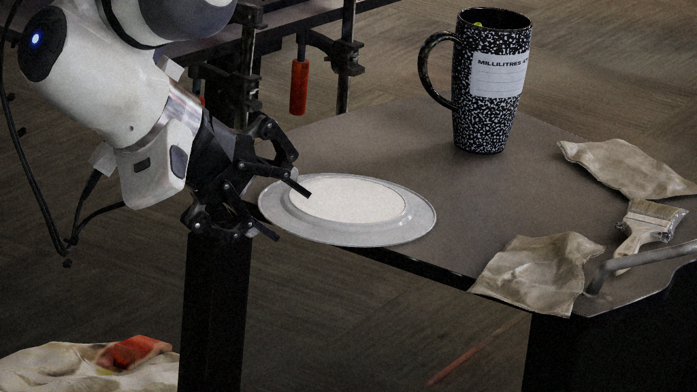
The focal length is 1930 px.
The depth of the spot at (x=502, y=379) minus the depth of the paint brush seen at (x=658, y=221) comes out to 3.9 feet.
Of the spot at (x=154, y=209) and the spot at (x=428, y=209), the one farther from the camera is the spot at (x=154, y=209).
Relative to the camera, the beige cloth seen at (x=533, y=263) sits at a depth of 6.4 feet.
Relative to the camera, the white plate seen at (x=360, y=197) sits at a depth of 6.8 feet.
